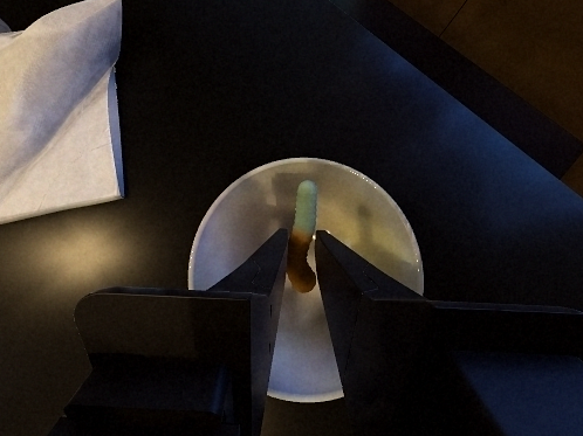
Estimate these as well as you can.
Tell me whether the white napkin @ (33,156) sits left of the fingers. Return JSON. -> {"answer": true}
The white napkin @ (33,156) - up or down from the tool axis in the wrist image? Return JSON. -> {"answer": "up"}
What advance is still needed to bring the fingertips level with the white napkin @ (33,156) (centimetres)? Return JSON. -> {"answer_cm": 8.5}
